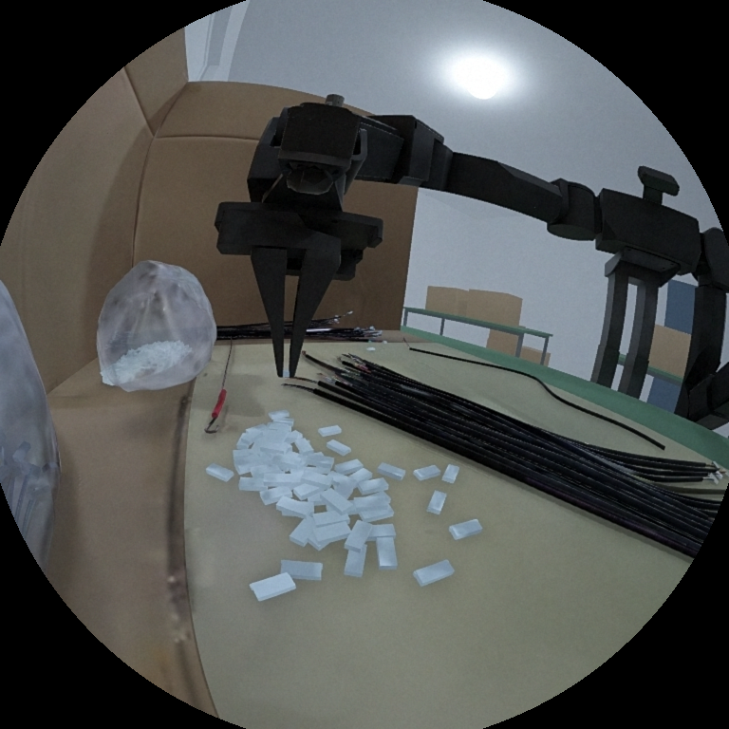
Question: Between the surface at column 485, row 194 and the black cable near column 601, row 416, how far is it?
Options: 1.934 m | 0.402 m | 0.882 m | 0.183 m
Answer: 0.402 m

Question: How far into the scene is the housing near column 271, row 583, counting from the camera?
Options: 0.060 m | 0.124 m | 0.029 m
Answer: 0.060 m

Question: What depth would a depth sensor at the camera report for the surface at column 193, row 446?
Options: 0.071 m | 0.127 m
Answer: 0.127 m

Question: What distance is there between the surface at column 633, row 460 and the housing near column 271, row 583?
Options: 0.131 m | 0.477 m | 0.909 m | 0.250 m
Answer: 0.250 m

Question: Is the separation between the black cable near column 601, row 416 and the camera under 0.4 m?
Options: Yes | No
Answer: Yes

